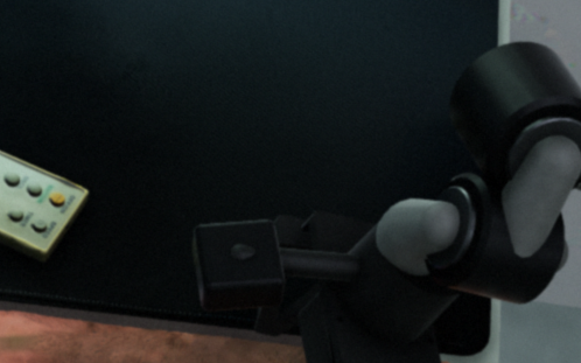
Question: Say whether the beige remote control at pixel 33,228 is located less than 400 centimetres from the camera that shot this.
Answer: Yes.

Question: Say whether the surface at 330,267 is located less than 400 centimetres from the camera that shot this.
Answer: Yes.

Question: Say whether the surface at 270,79 is located less than 100 centimetres from the camera that shot this.
Answer: No.

Question: Say whether the surface at 397,50 is located less than 100 centimetres from the camera that shot this.
Answer: No.

Question: Say whether the surface at 161,200 is located less than 500 centimetres from the camera that shot this.
Answer: Yes.

Question: Say whether the surface at 490,117 is located less than 300 centimetres from the camera that shot this.
Answer: Yes.

Question: Which one is farther, camera-wise: the surface at 74,250 or the surface at 562,141?
Answer: The surface at 74,250.

